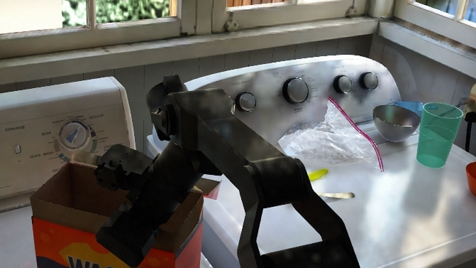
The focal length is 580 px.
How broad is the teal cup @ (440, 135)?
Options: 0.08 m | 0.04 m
0.08 m
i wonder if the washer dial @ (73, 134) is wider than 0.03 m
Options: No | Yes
Yes
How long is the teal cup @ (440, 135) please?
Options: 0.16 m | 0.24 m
0.16 m
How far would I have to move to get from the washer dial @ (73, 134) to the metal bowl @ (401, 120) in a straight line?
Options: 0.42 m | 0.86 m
0.86 m
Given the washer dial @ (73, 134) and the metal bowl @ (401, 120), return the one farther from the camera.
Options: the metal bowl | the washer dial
the metal bowl
